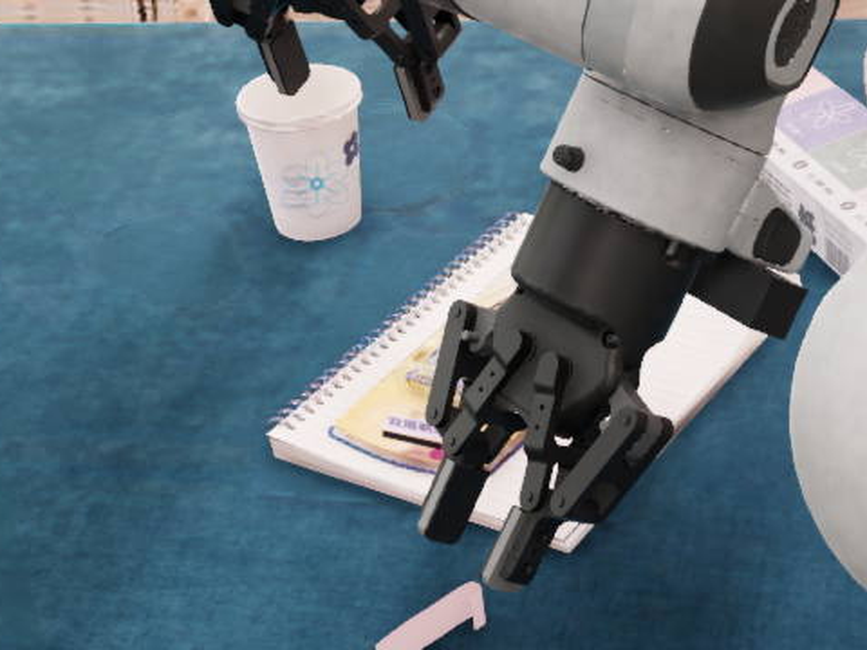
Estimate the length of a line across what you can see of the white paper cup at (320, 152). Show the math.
Real size ~ 6.1 cm
Edges: (254, 152), (358, 152)
Size in pixels = 358 - 254 = 104 px
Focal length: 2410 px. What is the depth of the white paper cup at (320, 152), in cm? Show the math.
Distance = focal length * real size / size in pixels = 2410 * 6.1 / 104 = 141.4 cm
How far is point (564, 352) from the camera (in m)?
1.05
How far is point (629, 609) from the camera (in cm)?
110.3
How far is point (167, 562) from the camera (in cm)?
117.4
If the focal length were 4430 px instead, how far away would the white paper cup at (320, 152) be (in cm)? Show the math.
Distance = focal length * real size / size in pixels = 4430 * 6.1 / 104 = 259.8 cm
